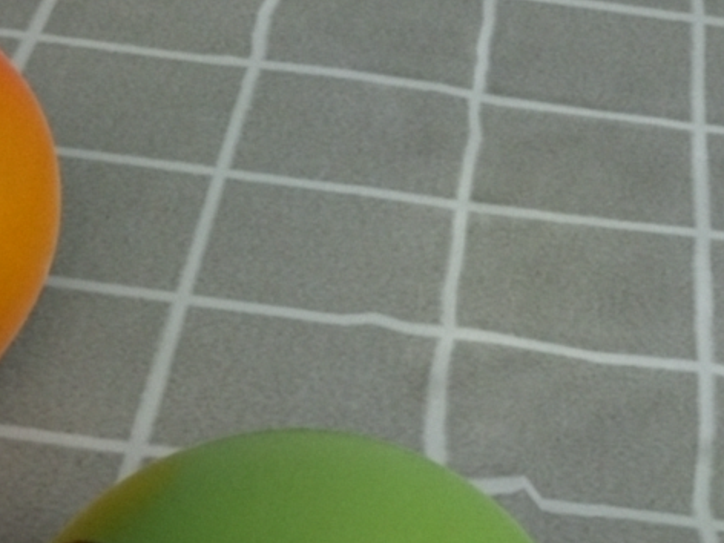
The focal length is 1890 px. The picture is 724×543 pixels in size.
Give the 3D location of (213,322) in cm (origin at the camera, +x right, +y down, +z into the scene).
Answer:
(-2.6, 0.9, 33.9)

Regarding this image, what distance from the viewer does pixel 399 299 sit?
347 mm

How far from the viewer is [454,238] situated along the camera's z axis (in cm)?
36.2

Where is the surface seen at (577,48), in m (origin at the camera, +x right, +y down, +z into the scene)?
(0.048, -0.049, 0.415)

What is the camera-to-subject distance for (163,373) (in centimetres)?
32.8

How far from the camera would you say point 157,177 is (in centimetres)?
37.0

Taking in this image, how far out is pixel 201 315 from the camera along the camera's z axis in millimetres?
340

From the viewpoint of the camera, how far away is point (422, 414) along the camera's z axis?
0.324 m

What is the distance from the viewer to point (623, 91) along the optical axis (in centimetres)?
40.5

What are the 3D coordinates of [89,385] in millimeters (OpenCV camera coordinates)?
(-46, 19, 325)

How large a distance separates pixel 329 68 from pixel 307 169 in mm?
36

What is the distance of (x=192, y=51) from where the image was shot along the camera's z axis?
404mm

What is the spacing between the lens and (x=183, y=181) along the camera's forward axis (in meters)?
0.370

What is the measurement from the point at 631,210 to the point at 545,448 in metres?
0.070
